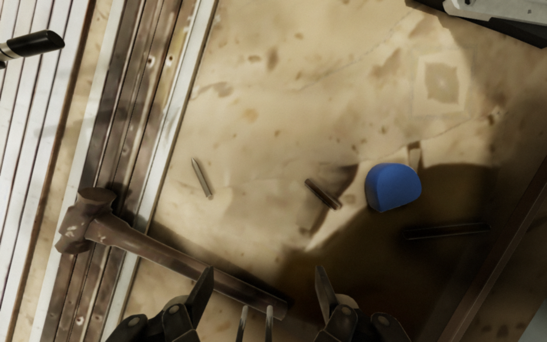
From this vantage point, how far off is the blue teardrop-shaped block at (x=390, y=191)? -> 22.3 cm.
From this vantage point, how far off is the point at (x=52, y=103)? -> 24.6 cm.
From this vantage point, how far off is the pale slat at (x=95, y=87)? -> 24.2 cm.
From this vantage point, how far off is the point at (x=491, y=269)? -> 25.2 cm.
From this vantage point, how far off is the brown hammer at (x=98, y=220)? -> 23.1 cm.
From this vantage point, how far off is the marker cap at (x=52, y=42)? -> 16.0 cm.
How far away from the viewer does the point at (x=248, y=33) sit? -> 23.9 cm.
